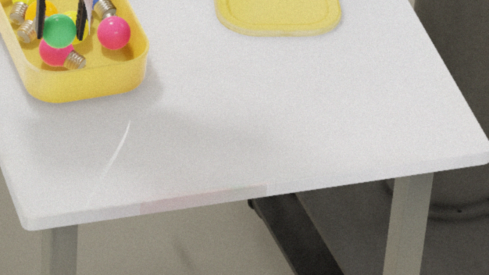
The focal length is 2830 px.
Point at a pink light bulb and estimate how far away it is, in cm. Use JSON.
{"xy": [108, 31], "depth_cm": 362.0}
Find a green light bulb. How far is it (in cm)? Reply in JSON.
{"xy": [62, 37], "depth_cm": 351.8}
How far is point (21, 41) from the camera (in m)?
3.645
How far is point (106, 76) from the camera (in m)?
3.550
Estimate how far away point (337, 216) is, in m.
4.100
